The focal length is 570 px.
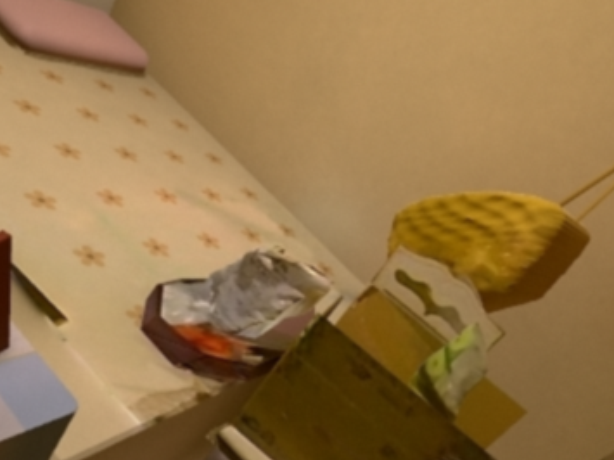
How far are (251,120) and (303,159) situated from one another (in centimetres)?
29.9

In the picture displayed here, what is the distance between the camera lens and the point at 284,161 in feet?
7.81

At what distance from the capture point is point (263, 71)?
240.1cm

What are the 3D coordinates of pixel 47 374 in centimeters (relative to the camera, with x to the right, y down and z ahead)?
(-35.7, 20.2, 79.8)

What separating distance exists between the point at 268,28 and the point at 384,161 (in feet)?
2.37

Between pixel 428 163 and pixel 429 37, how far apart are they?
0.42m

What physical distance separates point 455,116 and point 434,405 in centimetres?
111.1

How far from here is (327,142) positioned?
226.7 centimetres

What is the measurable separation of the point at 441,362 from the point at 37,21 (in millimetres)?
1865

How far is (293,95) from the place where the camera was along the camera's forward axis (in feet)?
7.66

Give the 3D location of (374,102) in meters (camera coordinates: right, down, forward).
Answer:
(0.256, -0.457, 2.151)

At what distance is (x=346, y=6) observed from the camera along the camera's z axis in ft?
7.17

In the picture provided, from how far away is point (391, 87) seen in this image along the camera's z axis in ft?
6.92

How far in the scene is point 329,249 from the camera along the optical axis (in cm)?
229.7

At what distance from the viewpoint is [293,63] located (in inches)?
91.52

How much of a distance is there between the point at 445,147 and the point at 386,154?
0.738ft

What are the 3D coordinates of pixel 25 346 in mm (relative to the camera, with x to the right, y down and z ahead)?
(-394, 167, 817)

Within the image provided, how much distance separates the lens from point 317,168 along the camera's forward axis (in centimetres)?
230.0
